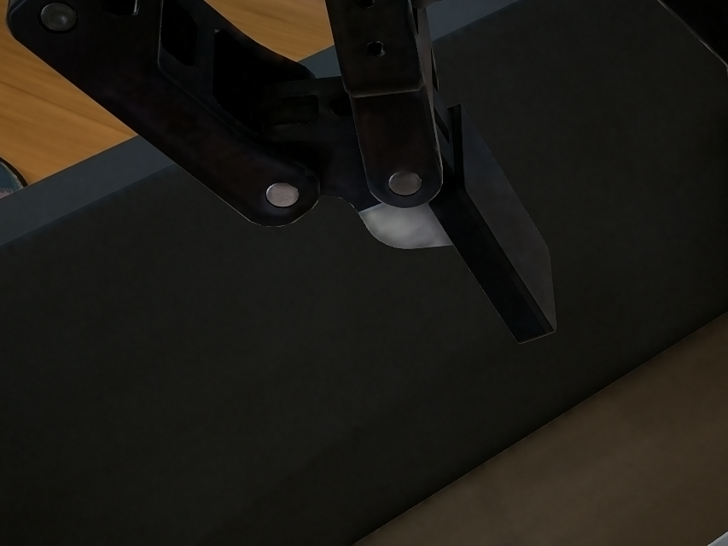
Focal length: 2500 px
<question>Please tell me the depth of the surface at (429, 443) as seen from the camera.</question>
<answer>728 mm.</answer>
<question>what is distance between the surface at (113, 30) and the surface at (310, 184)</question>
<answer>42 mm.</answer>
<question>How far back from the lens is the surface at (113, 30)?</question>
<answer>368 mm.</answer>
<question>please estimate depth for the surface at (310, 184)</question>
<answer>389 mm.</answer>
<question>Check: the surface at (416, 229) nearer than 200 mm to camera?</question>
<answer>No.</answer>
<question>Tell me if the surface at (652, 366) is nearer to the camera than 500 mm.</question>
<answer>No.</answer>
